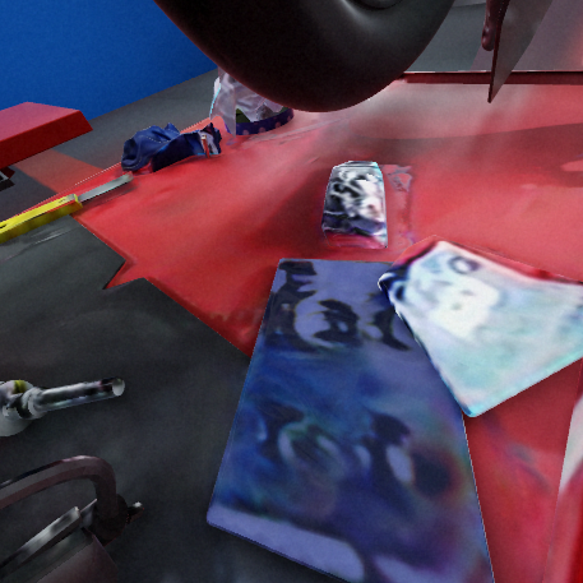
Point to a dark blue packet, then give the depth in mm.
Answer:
(319,444), 117 mm

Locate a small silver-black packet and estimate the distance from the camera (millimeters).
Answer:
(357, 221), 220 millimeters

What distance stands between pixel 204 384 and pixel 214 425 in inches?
0.99

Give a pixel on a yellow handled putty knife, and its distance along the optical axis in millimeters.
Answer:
(35, 218), 299 millimeters

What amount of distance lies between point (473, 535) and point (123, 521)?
0.438 ft

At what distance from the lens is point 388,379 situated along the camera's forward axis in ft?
0.438

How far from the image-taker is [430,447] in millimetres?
111

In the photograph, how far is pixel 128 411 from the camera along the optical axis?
0.471 ft

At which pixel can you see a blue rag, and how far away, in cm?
[143,144], 36.7 cm

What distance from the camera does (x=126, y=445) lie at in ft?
0.431

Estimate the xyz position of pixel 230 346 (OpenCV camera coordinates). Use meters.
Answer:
(-0.041, 0.038, 0.163)

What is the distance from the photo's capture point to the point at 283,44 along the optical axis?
198 millimetres

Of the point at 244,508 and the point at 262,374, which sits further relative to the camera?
the point at 262,374

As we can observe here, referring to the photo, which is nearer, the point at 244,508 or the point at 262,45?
the point at 244,508

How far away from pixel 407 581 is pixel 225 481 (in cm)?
7.7

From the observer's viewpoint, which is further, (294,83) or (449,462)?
(294,83)

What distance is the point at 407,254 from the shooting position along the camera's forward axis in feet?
0.615

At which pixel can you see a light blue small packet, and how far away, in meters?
(466,290), 0.159 meters

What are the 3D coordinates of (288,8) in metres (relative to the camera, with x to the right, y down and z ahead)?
(-0.002, -0.194, 0.177)

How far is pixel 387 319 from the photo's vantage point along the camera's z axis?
0.517ft

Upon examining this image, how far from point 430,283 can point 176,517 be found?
0.188m

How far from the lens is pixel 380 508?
0.329ft
